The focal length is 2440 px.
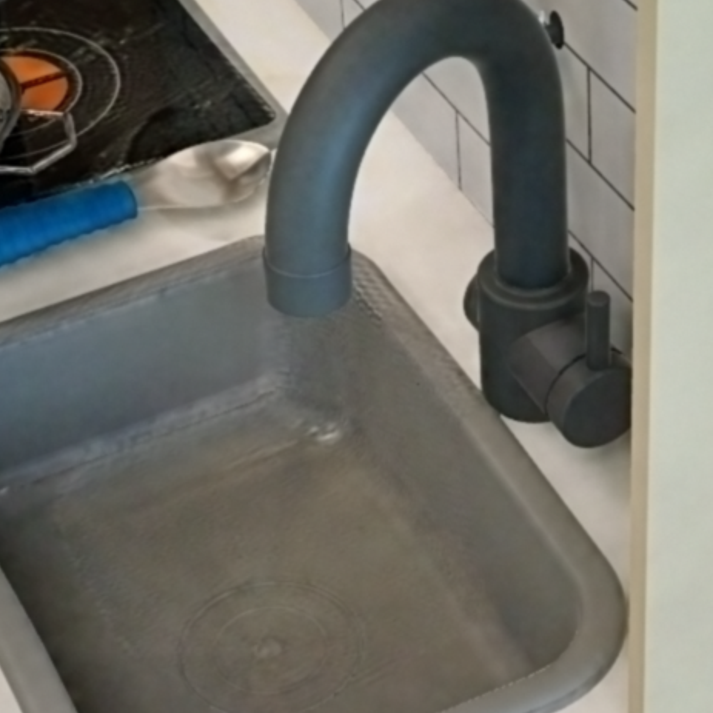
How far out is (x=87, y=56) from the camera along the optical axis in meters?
0.975

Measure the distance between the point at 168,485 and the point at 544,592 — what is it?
176 mm

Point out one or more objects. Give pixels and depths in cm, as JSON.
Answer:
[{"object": "spoon", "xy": [233, 176], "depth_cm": 91.1}, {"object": "tap spout", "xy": [421, 31], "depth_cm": 67.1}, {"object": "tap lever", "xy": [578, 393], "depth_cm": 75.0}]

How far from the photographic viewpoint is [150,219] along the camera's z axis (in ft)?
2.943

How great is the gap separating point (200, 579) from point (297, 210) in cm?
21.6

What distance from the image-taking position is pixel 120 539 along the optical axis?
866 millimetres

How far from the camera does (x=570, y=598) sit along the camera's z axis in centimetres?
74.7

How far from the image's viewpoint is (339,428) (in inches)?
35.40

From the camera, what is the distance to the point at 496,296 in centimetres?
77.0

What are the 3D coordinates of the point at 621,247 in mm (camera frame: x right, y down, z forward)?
(85, -35, 782)

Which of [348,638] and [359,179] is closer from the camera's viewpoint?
[348,638]

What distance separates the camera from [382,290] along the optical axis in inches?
33.47

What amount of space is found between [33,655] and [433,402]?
0.166 m

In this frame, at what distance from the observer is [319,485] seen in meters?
0.881

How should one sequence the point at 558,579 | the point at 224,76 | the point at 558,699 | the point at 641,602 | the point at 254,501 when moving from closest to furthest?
the point at 641,602
the point at 558,699
the point at 558,579
the point at 254,501
the point at 224,76

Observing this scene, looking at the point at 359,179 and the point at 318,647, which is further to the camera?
the point at 359,179

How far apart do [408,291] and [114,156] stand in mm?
138

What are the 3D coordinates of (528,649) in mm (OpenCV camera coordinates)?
(56, 95, 796)
